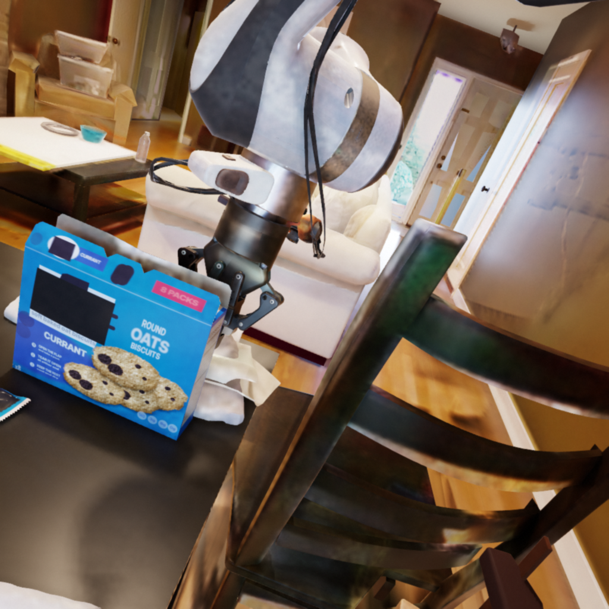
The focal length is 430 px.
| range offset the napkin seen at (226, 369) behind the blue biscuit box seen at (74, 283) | 105 millimeters. |
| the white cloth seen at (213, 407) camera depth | 484 millimeters. |
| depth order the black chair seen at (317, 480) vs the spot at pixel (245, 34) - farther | The black chair seen at (317, 480). |
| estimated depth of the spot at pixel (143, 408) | 444 millimeters. |
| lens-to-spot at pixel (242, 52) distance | 281 millimeters. |
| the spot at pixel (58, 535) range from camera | 334 millimeters. |
